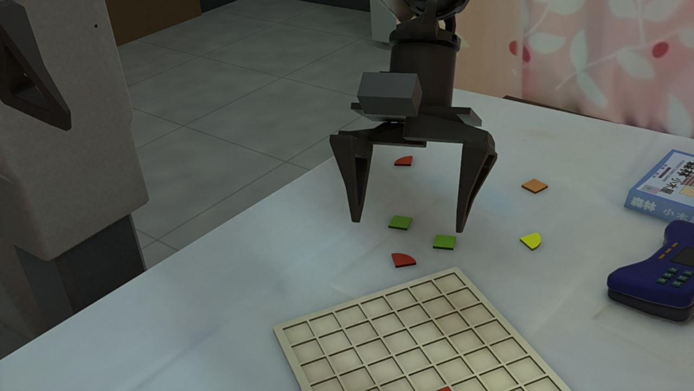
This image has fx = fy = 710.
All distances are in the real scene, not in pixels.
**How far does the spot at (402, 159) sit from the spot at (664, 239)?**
15.0 inches

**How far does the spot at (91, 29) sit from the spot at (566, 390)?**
25.4 inches

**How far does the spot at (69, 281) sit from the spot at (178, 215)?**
58.1 inches

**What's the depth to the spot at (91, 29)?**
32.4 inches

